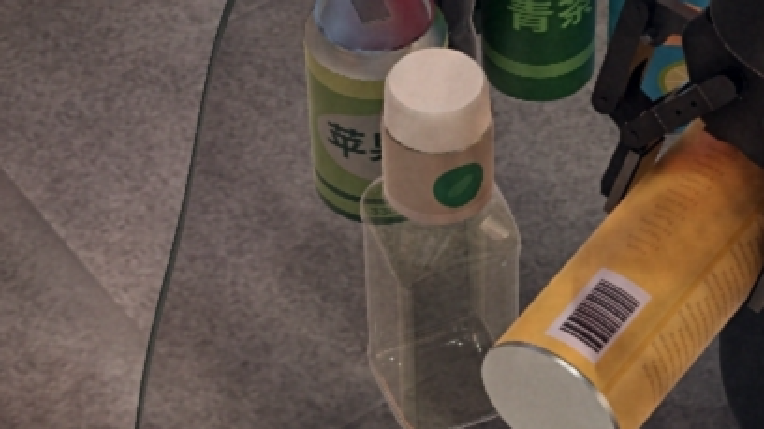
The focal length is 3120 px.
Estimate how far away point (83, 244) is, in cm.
203.3
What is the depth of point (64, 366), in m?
1.963
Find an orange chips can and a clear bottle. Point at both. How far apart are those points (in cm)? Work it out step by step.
Orange chips can: pixel (705, 235), depth ≈ 130.0 cm
Clear bottle: pixel (435, 321), depth ≈ 136.2 cm
Offset across the image ≈ 12.1 cm
Depth offset = 136.2 - 130.0 = 6.2 cm
Straight-line distance = √(offset across the image² + depth offset²) = √(12.1² + 6.2²) = 13.6 cm
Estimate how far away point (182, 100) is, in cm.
212.3
